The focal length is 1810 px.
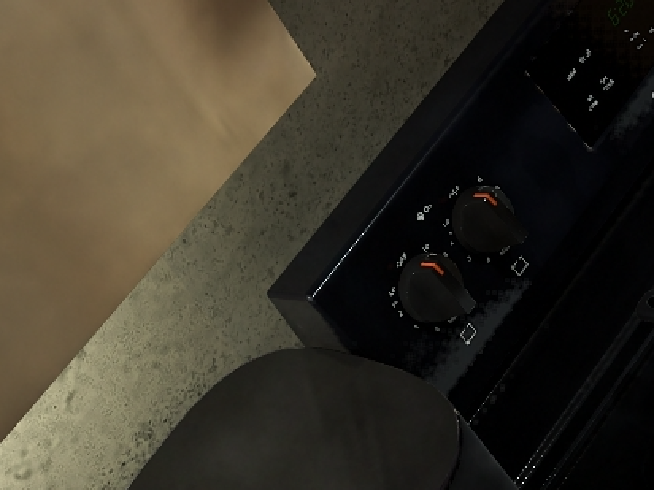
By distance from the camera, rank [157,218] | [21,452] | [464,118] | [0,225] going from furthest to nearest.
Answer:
[464,118] → [21,452] → [157,218] → [0,225]

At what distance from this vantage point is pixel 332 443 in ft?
4.226

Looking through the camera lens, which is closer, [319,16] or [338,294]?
[338,294]

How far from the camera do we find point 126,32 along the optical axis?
3.185ft

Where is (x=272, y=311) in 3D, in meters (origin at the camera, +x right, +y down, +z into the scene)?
(-0.044, 0.054, 1.465)

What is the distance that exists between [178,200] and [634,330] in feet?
2.161

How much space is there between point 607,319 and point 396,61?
284mm

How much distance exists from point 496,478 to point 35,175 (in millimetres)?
466

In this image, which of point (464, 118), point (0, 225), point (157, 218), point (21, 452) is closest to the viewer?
point (0, 225)

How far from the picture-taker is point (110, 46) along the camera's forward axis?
0.966 metres

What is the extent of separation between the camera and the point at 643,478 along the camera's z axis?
1458mm

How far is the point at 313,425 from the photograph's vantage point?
4.296 ft

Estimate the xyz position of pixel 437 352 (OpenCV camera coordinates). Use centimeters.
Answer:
(8.5, 8.3, 139.6)

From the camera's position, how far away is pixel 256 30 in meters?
1.030

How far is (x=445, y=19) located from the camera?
1.542 meters

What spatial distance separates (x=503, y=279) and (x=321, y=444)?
0.757 feet

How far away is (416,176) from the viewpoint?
1394 millimetres

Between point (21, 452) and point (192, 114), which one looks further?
point (21, 452)

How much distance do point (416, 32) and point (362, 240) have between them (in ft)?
0.784

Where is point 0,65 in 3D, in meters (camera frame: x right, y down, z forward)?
(-0.167, -0.092, 0.923)

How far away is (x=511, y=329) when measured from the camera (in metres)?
1.446

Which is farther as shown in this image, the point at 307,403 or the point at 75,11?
the point at 307,403

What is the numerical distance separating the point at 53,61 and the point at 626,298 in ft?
2.456
